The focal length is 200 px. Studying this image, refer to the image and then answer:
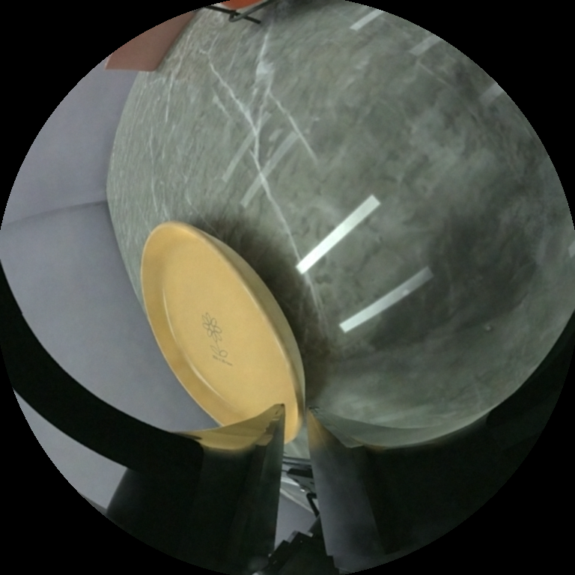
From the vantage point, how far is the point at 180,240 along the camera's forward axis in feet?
0.445

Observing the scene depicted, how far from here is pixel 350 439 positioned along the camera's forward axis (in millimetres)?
32

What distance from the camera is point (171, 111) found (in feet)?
0.403

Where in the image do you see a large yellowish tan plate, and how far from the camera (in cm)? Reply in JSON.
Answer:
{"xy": [206, 284], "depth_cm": 14.2}

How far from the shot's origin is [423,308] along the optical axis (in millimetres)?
73

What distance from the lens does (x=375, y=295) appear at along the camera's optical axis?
3.30 inches

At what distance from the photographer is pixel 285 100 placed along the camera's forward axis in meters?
0.073

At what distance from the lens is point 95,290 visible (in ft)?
0.967

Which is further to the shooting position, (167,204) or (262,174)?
(167,204)

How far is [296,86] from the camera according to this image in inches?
2.64

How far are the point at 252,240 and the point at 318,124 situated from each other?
0.072m

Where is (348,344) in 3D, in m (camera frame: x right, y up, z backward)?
(0.032, -0.029, -0.099)

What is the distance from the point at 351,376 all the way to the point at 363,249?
7.0 cm

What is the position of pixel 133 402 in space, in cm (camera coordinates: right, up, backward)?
(-28.0, -20.9, -24.9)

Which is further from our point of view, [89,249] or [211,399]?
[89,249]

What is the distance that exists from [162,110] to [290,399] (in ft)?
1.005

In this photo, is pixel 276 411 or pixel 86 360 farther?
pixel 86 360

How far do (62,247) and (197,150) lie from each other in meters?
0.487
